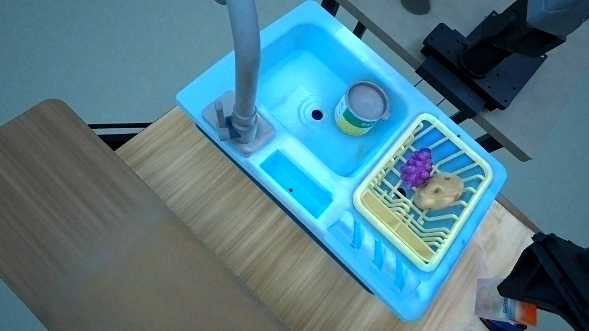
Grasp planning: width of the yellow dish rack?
approx. 5.1in
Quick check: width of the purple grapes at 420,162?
approx. 1.7in
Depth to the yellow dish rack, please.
approx. 13.3in
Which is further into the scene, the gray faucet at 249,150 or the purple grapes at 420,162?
the purple grapes
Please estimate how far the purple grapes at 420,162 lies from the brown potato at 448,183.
approx. 1.8in
